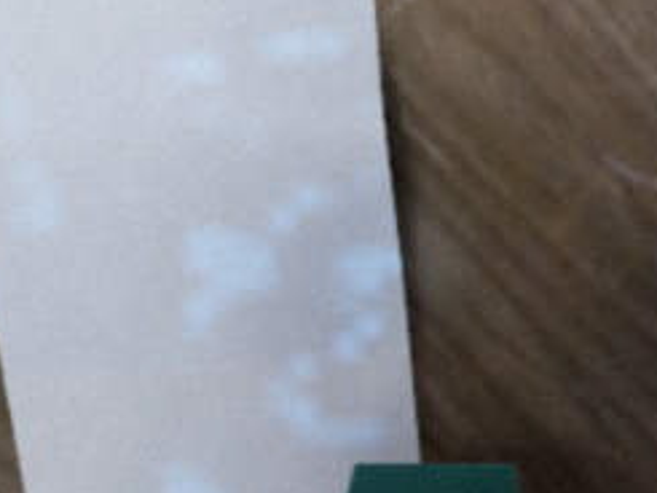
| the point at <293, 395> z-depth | 163 millimeters |
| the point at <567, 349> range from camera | 156 millimeters |
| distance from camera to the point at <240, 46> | 151 millimeters |
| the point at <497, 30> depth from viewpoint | 146 millimeters |
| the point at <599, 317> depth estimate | 154 millimeters |
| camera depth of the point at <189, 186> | 156 millimeters |
